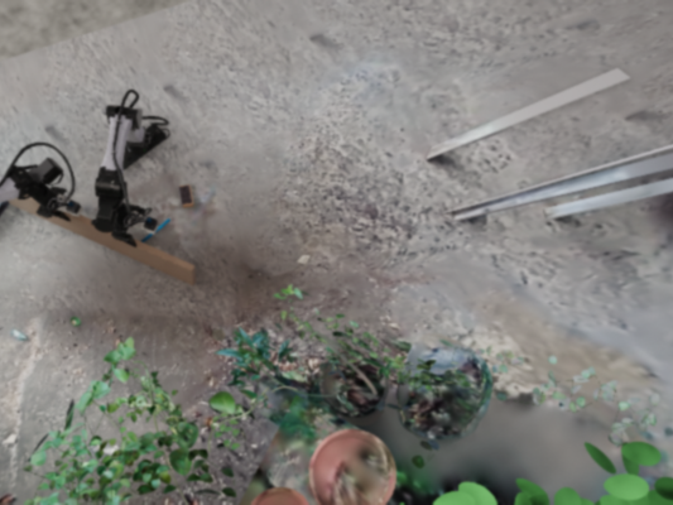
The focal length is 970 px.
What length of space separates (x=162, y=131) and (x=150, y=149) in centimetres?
7.6

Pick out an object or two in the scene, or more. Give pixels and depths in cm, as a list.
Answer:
- pale grey strip (581, 205): 349.7 cm
- plant pot (368, 405): 297.1 cm
- terracotta pot (349, 466): 265.5 cm
- light grey strip (607, 81): 372.1 cm

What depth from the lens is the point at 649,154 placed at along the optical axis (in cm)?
363.4

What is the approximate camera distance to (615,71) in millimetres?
3743

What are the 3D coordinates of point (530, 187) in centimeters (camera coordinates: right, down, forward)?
(70.4, -23.6, 350.6)

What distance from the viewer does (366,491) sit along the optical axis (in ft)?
8.653

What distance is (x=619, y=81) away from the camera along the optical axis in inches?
146.78

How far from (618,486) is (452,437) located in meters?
0.867

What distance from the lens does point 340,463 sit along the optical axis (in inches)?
104.54

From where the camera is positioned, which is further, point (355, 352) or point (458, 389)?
point (458, 389)

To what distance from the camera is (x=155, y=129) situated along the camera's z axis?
3.392 meters

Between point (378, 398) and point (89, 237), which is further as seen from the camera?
point (89, 237)

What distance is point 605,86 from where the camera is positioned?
3.711 m

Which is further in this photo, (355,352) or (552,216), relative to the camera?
(552,216)

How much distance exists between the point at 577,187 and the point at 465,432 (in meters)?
1.102

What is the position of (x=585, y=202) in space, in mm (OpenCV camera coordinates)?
(901, -181, 3503)

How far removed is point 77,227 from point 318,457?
1131 mm

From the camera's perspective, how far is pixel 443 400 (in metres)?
2.973
